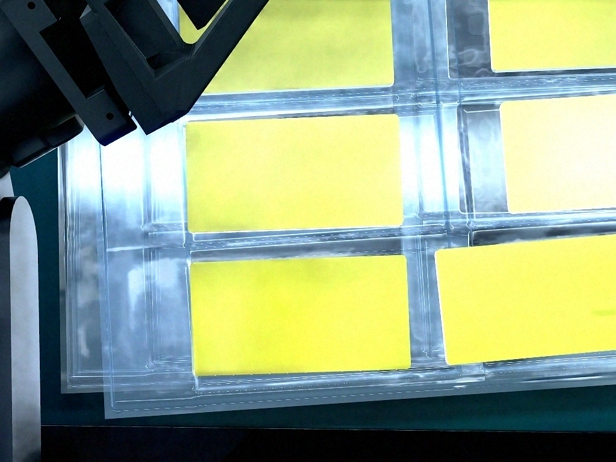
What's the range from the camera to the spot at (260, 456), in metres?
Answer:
1.099 m
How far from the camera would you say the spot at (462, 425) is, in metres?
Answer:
0.612 m
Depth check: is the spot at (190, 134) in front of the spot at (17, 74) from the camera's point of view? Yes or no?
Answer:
no
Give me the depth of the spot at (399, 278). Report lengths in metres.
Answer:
0.566 m
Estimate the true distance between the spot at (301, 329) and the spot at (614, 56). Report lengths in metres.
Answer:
0.199 m
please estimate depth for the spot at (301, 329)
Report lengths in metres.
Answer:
0.564 m
